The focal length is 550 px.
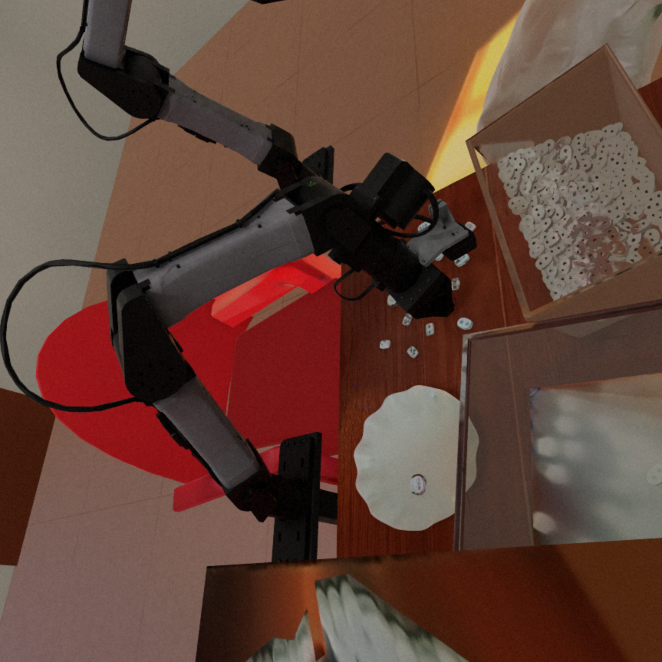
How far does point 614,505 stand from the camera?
550mm

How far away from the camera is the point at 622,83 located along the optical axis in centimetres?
63.1

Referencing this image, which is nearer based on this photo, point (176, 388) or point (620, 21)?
point (176, 388)

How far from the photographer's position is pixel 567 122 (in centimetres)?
71.6

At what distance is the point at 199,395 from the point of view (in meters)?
0.632

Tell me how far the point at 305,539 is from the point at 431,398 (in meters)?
0.285

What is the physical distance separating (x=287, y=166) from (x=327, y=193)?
47.8 centimetres

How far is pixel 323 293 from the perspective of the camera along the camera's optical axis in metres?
1.210

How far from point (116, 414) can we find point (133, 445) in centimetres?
7.9

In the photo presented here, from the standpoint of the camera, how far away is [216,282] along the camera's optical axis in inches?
22.53

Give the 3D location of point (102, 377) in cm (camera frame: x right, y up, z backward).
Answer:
(-49.8, -10.1, -119.6)

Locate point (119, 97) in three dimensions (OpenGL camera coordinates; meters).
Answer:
(-0.331, 0.365, -0.877)

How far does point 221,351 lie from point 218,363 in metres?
0.033

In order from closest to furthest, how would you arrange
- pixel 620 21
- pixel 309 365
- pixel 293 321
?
pixel 620 21, pixel 309 365, pixel 293 321

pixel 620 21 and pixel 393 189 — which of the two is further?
pixel 620 21

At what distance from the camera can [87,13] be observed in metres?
0.810

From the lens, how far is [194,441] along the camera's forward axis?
0.666m
